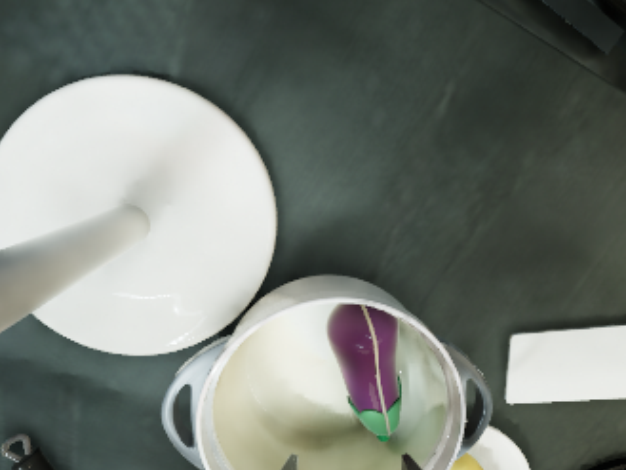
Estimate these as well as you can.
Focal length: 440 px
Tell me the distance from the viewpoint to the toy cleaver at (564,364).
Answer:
I'd estimate 24.8 cm.
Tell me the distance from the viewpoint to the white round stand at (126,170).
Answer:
I'd estimate 20.9 cm.
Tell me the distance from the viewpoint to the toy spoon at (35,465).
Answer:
I'd estimate 24.0 cm.
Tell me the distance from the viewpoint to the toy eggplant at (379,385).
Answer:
I'd estimate 21.3 cm.
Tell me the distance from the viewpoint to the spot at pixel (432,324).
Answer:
I'd estimate 24.6 cm.
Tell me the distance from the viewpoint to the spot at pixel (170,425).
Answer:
I'd estimate 19.9 cm.
